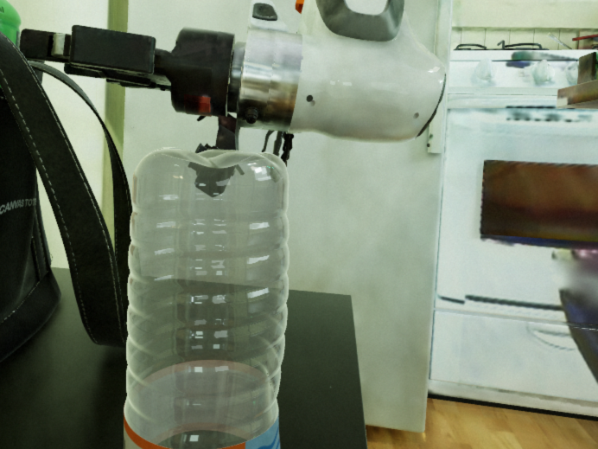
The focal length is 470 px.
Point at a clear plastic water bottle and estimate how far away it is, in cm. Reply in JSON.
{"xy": [197, 214], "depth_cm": 15.4}
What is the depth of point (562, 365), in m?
1.186
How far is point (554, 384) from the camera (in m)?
1.190
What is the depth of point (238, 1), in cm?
103.9
